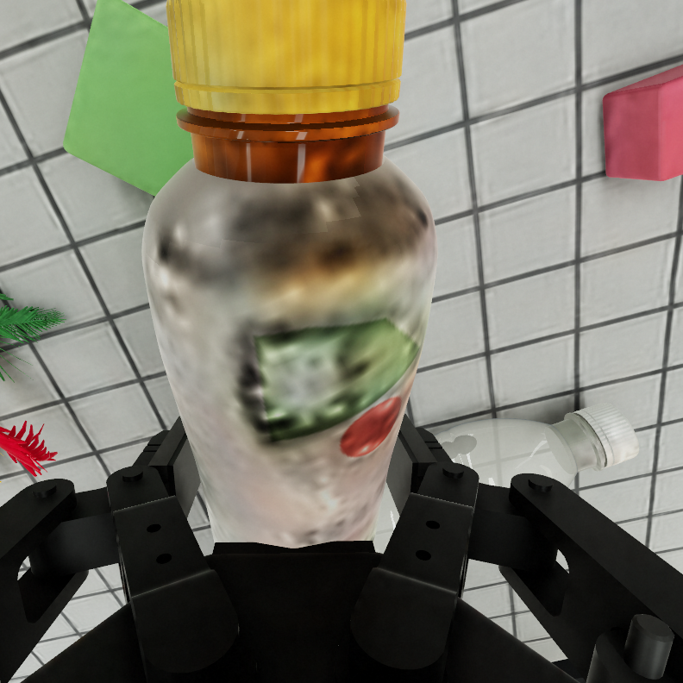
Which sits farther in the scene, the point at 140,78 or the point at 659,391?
the point at 659,391

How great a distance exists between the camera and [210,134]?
70 mm

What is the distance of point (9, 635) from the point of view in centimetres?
7.3

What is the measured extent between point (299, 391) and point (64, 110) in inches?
7.45

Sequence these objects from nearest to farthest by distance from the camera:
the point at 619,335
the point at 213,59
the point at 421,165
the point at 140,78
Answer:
the point at 213,59 < the point at 140,78 < the point at 421,165 < the point at 619,335

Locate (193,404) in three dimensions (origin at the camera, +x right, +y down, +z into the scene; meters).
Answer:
(-0.032, 0.014, 0.090)

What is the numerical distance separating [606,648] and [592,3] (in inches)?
9.02

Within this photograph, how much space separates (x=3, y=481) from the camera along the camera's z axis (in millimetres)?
253

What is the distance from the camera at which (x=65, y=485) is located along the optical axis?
95 millimetres

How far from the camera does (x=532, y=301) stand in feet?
0.810

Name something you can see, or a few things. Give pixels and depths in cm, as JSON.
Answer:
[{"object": "pinkish red cube", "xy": [669, 144], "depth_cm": 19.0}]

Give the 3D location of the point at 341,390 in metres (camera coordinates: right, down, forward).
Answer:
(-0.001, 0.010, 0.083)

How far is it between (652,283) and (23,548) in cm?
28.7

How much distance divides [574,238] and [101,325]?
0.244 metres

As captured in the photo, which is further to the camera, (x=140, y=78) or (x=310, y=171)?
(x=140, y=78)

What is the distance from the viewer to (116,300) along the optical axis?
8.65 inches

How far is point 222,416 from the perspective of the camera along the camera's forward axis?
8.7cm

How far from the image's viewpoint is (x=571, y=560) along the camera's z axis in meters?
0.088
